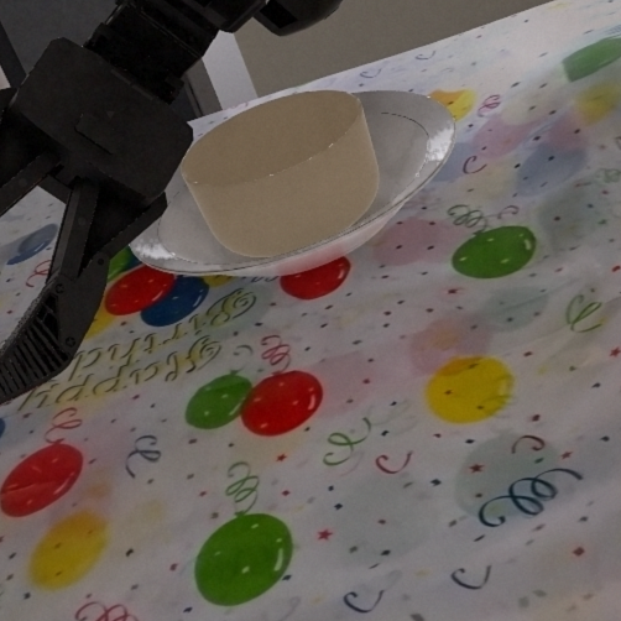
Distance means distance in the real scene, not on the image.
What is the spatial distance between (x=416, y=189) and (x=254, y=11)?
160mm

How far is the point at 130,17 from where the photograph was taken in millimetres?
578

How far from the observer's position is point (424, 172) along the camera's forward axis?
676 millimetres

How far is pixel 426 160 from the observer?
0.693 metres

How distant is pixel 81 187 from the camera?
58.5 centimetres

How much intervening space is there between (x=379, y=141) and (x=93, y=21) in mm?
384

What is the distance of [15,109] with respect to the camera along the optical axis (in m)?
0.566

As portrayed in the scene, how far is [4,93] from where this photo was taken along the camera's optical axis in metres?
0.579

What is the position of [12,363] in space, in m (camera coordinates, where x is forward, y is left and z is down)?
(0.551, 0.130, 0.023)

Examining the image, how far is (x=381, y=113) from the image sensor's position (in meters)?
0.767

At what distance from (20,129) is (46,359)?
0.349ft

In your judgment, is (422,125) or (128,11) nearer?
(128,11)

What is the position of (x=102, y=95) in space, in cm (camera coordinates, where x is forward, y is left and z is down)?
(58.2, 9.6, -9.9)

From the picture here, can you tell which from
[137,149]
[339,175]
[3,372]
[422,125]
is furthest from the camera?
[422,125]

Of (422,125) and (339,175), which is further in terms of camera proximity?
(422,125)

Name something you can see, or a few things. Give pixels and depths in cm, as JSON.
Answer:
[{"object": "cream bowl", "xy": [317, 168], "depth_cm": 66.8}]

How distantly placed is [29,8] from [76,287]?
1.789 feet

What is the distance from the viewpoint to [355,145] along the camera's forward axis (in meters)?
0.683
